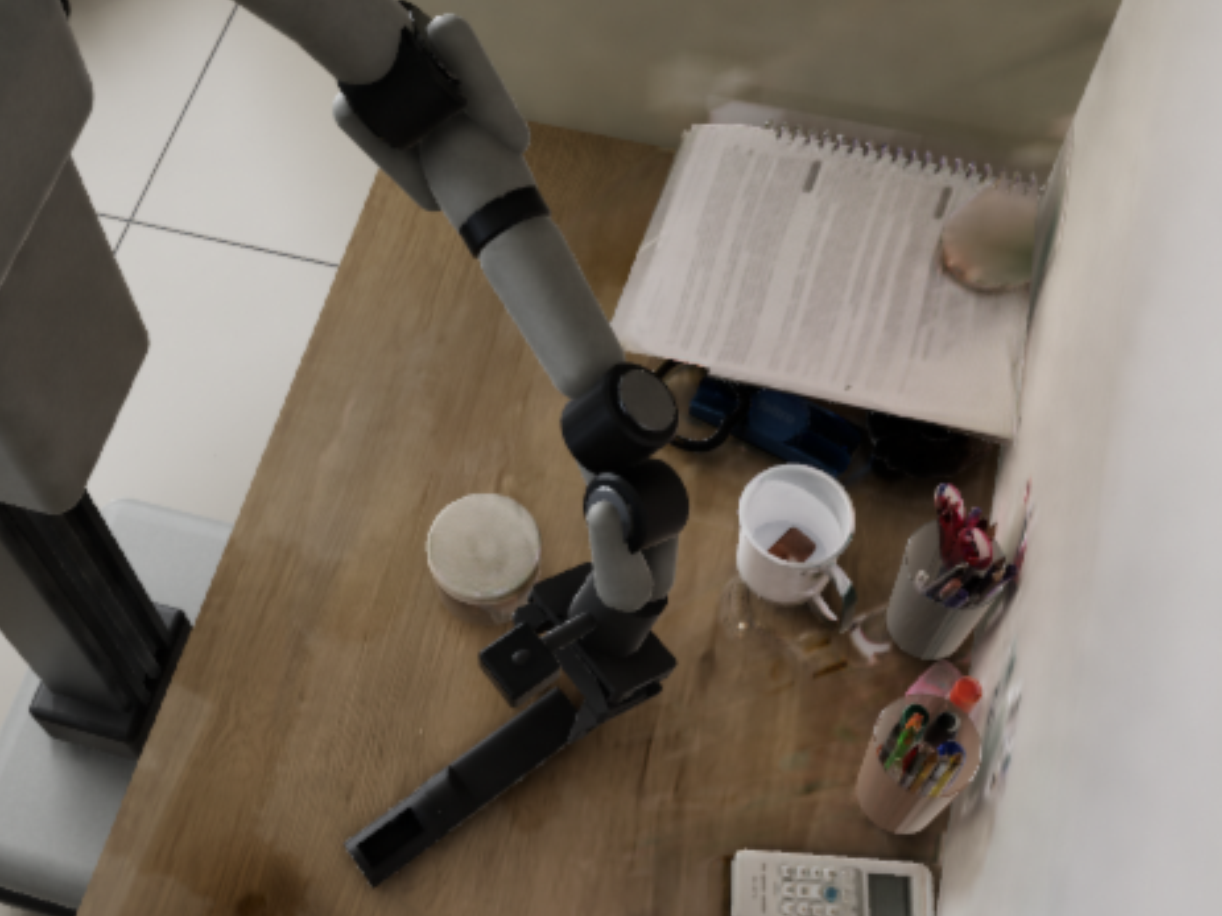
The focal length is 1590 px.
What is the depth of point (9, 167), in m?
0.897
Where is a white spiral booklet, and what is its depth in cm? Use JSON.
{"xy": [740, 289], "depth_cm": 131.5}
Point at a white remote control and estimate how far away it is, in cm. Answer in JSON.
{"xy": [803, 885], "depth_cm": 113.4}
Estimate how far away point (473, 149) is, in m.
1.101
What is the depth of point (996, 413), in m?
1.254
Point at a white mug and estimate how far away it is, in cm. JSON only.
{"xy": [790, 492], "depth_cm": 125.1}
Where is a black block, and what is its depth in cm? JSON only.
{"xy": [423, 806], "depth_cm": 118.0}
